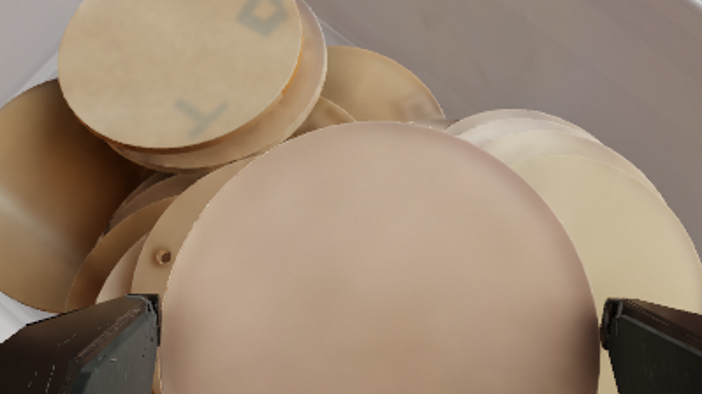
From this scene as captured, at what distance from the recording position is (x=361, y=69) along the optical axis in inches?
7.53

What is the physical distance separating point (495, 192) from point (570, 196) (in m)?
0.058

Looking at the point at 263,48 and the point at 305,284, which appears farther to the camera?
the point at 263,48

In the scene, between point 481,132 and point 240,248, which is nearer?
point 240,248

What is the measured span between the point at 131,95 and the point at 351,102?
4.3cm

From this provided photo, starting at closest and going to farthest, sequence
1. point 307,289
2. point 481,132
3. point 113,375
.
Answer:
point 113,375
point 307,289
point 481,132

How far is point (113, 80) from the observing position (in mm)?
181

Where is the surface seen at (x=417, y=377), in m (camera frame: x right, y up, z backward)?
(0.007, -0.019, -0.100)

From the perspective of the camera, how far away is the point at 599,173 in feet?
0.529

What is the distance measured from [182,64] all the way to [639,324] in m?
0.114

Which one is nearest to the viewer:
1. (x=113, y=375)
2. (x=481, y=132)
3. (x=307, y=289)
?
(x=113, y=375)

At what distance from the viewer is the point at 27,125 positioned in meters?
0.186

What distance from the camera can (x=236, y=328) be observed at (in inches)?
3.95

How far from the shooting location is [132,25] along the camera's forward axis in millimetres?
187

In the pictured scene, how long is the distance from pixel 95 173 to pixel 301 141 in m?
0.091

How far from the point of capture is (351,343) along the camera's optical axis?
0.330 feet

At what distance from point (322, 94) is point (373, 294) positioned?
0.094 m

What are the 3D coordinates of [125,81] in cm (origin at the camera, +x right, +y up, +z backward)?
(-4.3, 2.2, -18.0)

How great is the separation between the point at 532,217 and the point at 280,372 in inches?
1.28

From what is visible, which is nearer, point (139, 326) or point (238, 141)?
point (139, 326)

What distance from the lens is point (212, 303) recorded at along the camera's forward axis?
101mm

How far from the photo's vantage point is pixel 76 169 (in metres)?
0.184

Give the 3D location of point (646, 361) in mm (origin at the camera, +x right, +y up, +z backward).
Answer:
(28, -16, -90)
